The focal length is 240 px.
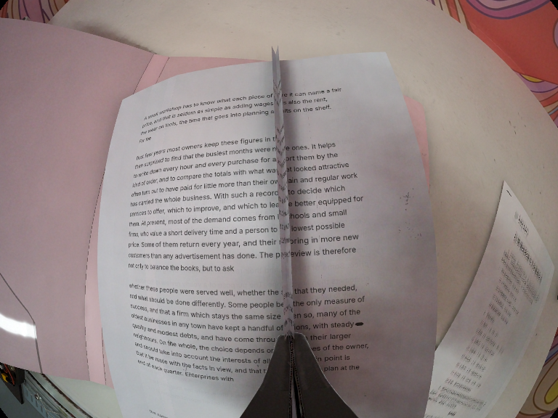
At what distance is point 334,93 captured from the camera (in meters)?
0.11

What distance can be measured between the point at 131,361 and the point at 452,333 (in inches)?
9.76

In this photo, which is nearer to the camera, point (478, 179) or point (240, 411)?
point (240, 411)

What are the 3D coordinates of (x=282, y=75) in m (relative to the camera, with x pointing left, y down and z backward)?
(-0.002, -0.076, -0.120)

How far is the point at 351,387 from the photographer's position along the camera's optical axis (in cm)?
8.4

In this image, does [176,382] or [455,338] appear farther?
[455,338]

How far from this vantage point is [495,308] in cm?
15.8

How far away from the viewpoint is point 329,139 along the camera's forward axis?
10.8cm

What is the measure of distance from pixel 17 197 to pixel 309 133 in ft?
0.72

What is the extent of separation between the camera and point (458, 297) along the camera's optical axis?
159 millimetres

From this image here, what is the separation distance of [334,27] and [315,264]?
233mm

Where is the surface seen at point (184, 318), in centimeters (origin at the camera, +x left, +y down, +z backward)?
(4.4, 5.1, -9.6)

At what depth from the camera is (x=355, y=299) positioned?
0.303 ft

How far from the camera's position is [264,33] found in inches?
7.18

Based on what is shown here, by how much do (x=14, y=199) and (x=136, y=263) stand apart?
135mm

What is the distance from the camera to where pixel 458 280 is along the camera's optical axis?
0.529 ft

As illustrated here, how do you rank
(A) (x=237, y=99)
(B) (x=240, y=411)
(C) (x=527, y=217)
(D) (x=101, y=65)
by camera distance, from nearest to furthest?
(B) (x=240, y=411) < (A) (x=237, y=99) < (D) (x=101, y=65) < (C) (x=527, y=217)

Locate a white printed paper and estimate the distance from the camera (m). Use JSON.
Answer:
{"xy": [492, 337], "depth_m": 0.153}
